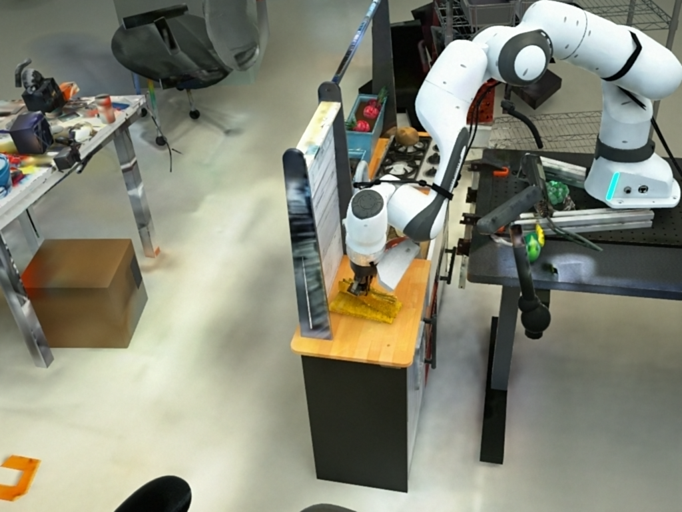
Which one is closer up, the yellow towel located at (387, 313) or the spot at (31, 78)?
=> yellow towel located at (387, 313)
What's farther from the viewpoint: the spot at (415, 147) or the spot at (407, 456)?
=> spot at (415, 147)
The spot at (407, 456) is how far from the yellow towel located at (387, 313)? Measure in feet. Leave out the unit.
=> 1.5
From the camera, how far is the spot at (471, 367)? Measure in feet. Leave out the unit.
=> 8.2
